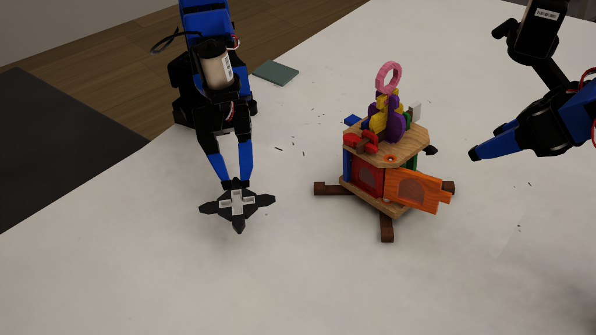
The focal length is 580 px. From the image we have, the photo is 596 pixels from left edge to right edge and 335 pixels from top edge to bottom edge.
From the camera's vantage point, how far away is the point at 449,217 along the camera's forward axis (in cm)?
69.4

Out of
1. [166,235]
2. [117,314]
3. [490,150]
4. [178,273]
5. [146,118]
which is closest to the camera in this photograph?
[490,150]

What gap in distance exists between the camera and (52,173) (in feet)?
2.955

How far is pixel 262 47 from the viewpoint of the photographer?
258.8 cm

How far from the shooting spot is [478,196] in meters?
0.719

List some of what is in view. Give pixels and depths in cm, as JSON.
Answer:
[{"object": "ring", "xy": [388, 92], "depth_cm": 63.4}, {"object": "wooden octagonal panel", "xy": [398, 153], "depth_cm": 65.2}, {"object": "yellow plate", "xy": [375, 120], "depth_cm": 64.3}, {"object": "door", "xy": [418, 198], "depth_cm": 65.9}, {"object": "purple plate", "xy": [395, 132], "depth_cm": 65.7}, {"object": "star", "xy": [206, 209], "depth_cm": 65.3}]

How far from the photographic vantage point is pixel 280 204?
729mm

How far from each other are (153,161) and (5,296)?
259 mm

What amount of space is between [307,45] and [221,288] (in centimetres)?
55.8

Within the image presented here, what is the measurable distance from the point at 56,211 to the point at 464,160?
0.539 meters

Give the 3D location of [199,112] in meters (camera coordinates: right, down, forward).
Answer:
(-0.115, -0.064, 0.673)

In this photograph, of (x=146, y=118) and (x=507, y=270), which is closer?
(x=507, y=270)

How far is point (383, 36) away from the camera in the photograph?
1059mm

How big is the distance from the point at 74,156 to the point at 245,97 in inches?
15.28

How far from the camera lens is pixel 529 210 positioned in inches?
27.39

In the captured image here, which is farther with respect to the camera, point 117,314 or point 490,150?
point 117,314

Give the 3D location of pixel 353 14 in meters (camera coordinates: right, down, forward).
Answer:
(0.108, -0.301, 1.135)

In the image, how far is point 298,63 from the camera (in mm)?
1001
